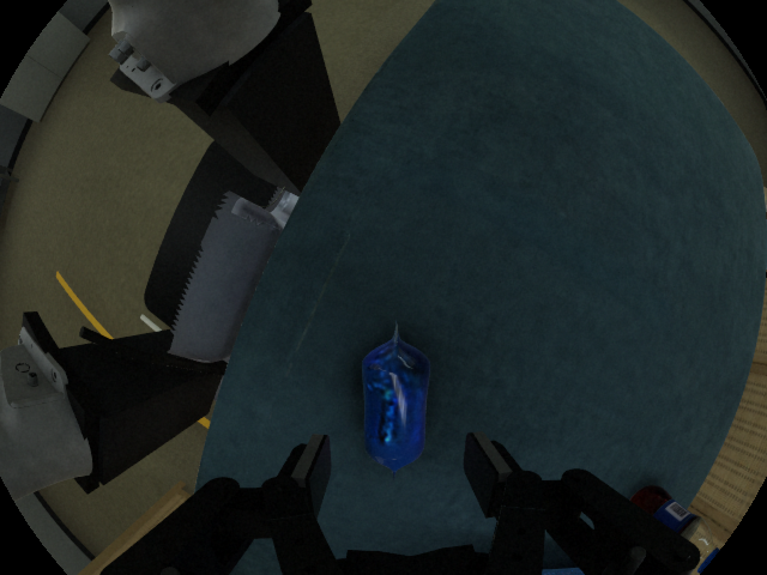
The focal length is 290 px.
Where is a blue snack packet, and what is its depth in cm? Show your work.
Pixel: (386, 365)
Endpoints: (364, 400), (426, 400)
Span in pixels = 426 - 364 = 62 px
Real span ≈ 3.7 cm
Distance from the camera = focal length * real span / span in pixels = 290 * 3.7 / 62 = 17.3 cm
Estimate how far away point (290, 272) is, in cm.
20.1
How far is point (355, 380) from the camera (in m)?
0.200
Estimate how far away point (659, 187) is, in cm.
20.0
